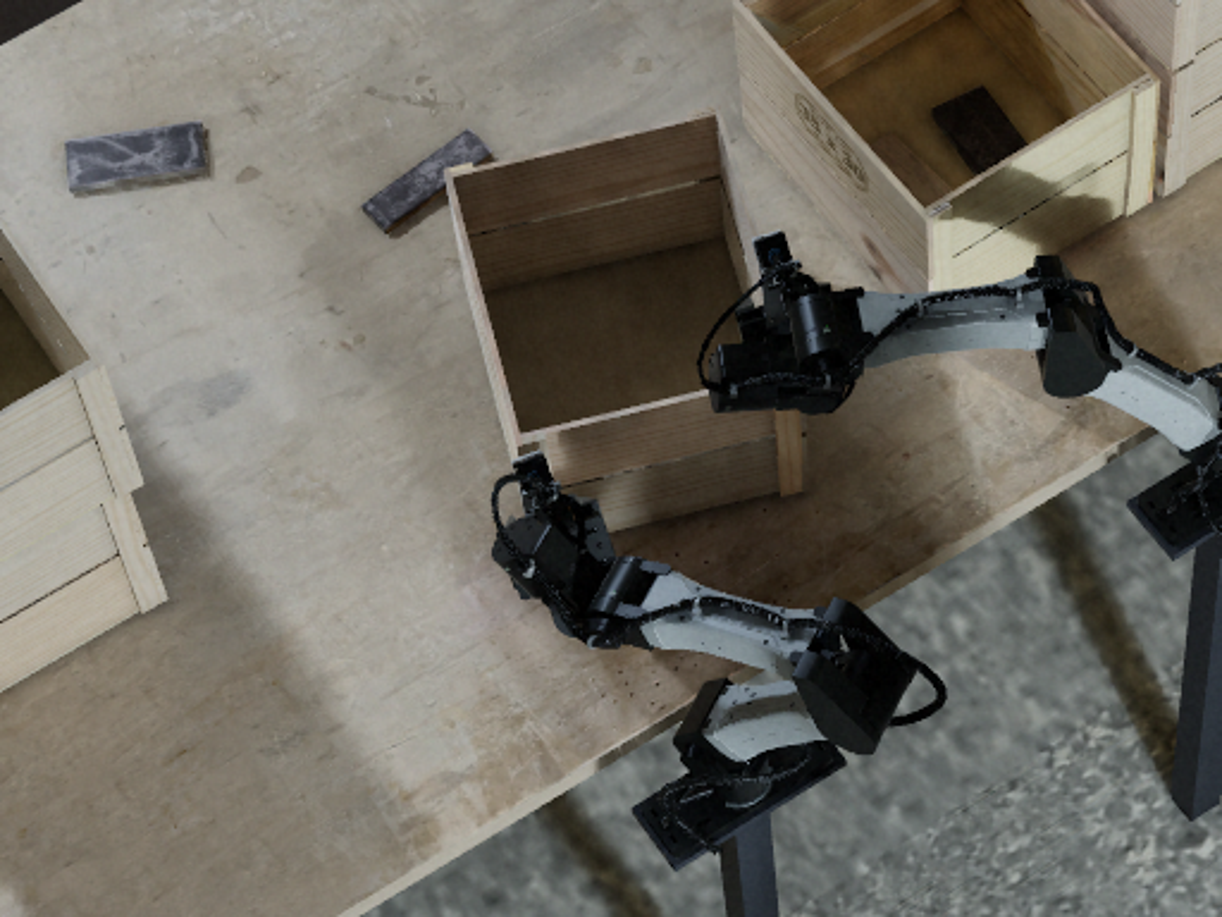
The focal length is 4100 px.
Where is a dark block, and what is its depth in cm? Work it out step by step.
Position in the image: (84, 154)
Endpoints: (67, 166), (204, 146)
Apparent size = sqrt((204 - 67)^2 + (166 - 146)^2) = 138 px
Actual size: about 15.6 cm
Depth = focal length * actual size / apparent size = 4100 * 15.6 / 138 = 463.5 cm
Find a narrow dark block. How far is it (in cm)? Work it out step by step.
Position in the image: (452, 154)
Endpoints: (372, 221), (483, 140)
Apparent size = sqrt((483 - 372)^2 + (221 - 140)^2) = 137 px
Actual size: about 15.7 cm
Depth = focal length * actual size / apparent size = 4100 * 15.7 / 137 = 469.9 cm
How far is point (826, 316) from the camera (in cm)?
393.2
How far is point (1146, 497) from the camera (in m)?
4.285
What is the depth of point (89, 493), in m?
4.092
